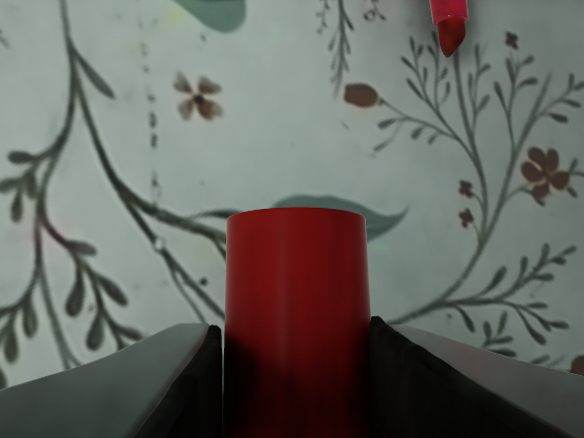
(1) Q: distance between pixel (75, 196) and the red pen cap near (279, 393)?
Solution: 9.0 centimetres.
(2) Given pixel (418, 104) and the red pen cap near (279, 393), return the one closer to the camera.
Solution: The red pen cap near (279, 393).
(3) what is distance of pixel (209, 220) to the camera
Solution: 17.1 centimetres.
(4) How far is pixel (576, 174) to pixel (88, 57)?
Solution: 12.0 centimetres.
(5) Compute the depth of pixel (576, 174) in camera coordinates.
Solution: 21.0 centimetres.
(6) How big is the depth gap between pixel (88, 57) and pixel (216, 395)?
Solution: 8.6 centimetres.
(7) Any idea how far pixel (209, 220) is from pixel (266, 369)?
Solution: 8.8 centimetres.
